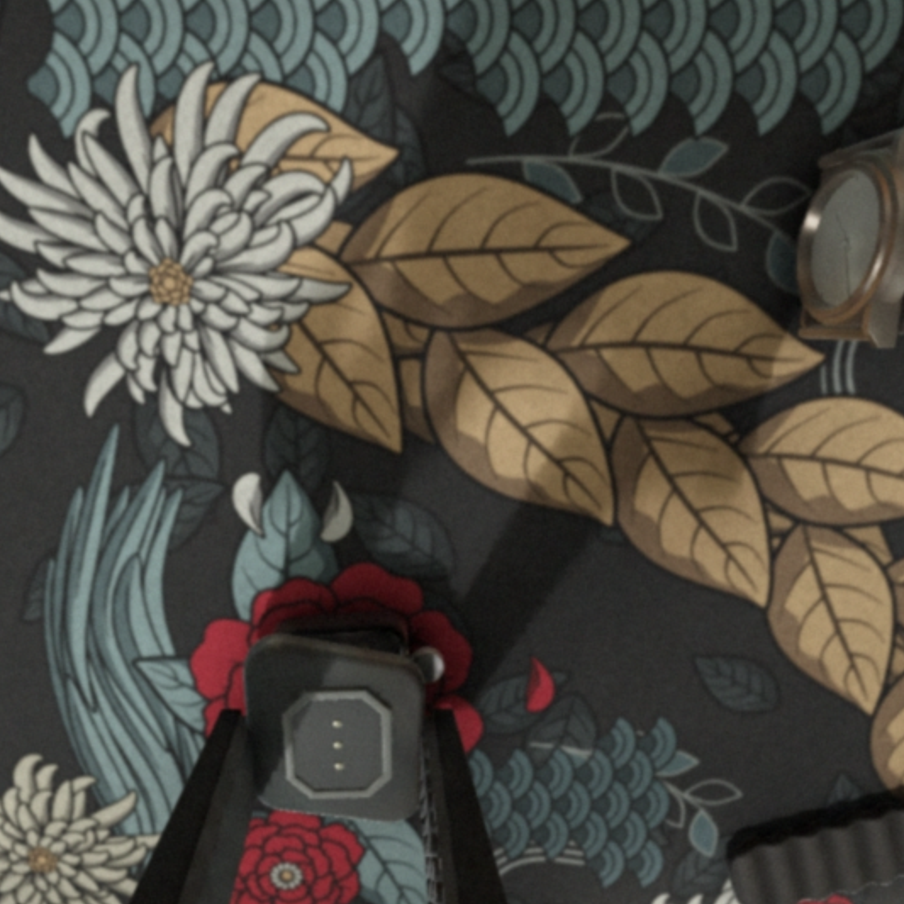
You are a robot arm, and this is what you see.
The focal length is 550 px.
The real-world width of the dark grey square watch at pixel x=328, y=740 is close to 4 cm.
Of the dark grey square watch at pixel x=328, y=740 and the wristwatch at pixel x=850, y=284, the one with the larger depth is the dark grey square watch.
